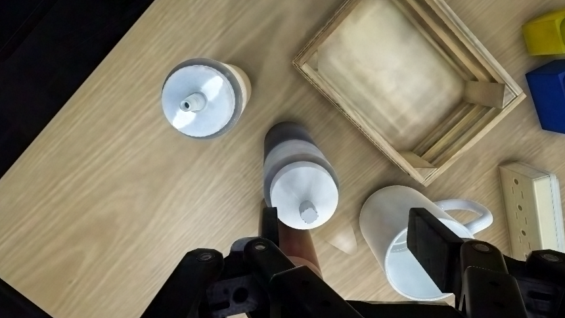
> Are my finger tips less than 0.03 m off from the sauce bottle seen at 284,150?
[A] Yes
[B] No
B
> Given the gripper's current pointing direction, how far ahead of the fingertips is the small yellow toy block seen at 563,25?
[A] 0.144 m
[B] 0.076 m
A
> Along the approach direction, how far is the white power strip seen at 533,219 past the fingertips?
[A] 0.072 m
[B] 0.143 m
[C] 0.283 m
B
> which direction should the robot hand go, and how much, to face the wooden basket seen at 431,71 straight on
[A] right 0.120 m / down 0.075 m
[B] left 0.120 m / up 0.075 m
[C] left 0.120 m / down 0.075 m
[D] right 0.120 m / up 0.075 m
D
> Is the small yellow toy block seen at 563,25 located on the left relative to the gripper in this image?
[A] No
[B] Yes
A
> The white power strip seen at 533,219, left or right of the fingertips, and how much?
[A] left 0.218 m
[B] right 0.218 m
B
> In the tool frame, what's the up-or-down component of the offset to the small yellow toy block seen at 563,25 from the tool axis?
[A] down 0.112 m
[B] up 0.112 m
B
